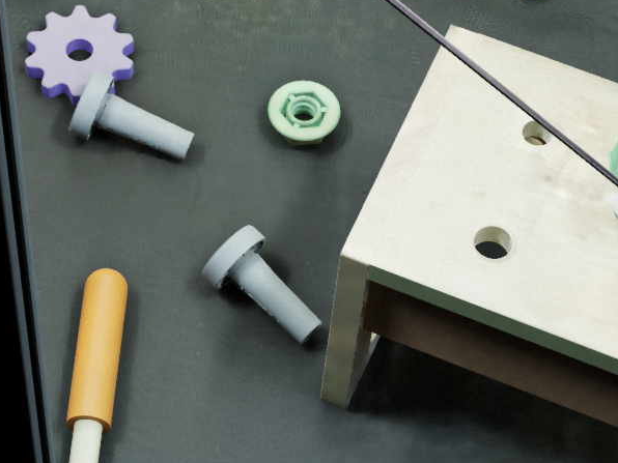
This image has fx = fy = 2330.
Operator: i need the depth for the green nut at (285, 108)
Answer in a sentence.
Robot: The range from the camera to the green nut at (285, 108) is 1121 millimetres.
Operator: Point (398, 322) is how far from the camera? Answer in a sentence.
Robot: The distance between the lens and point (398, 322) is 975 millimetres.
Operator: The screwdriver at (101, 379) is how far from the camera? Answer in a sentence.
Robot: The screwdriver at (101, 379) has a depth from the camera of 1024 millimetres.
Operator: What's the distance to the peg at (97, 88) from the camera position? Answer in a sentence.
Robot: In this image, the depth of the peg at (97, 88) is roughly 1090 millimetres.
